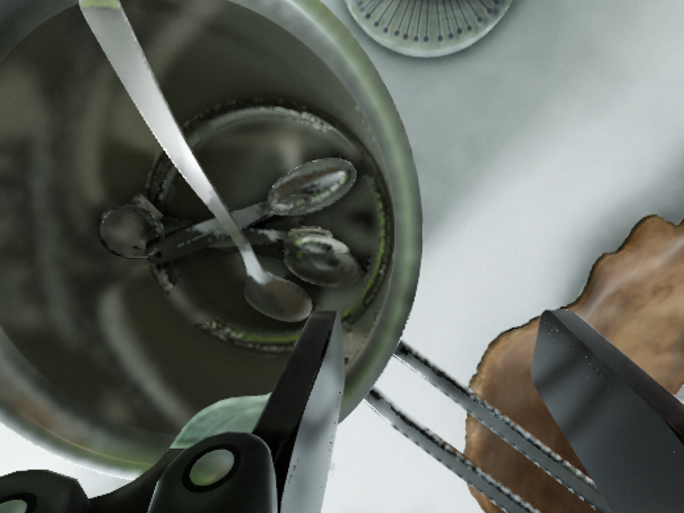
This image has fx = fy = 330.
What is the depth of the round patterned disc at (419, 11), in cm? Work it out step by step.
True size ≈ 8.3 cm
Edges: (345, 2), (496, 22)
Size in the image = √((496 − 345)² + (22 − 2)²) = 152 px
Depth = focal length × true size / size in the image = 330 × 8.3 / 152 = 18.0 cm
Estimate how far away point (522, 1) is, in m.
0.184
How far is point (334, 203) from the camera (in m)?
0.199
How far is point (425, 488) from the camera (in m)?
0.229
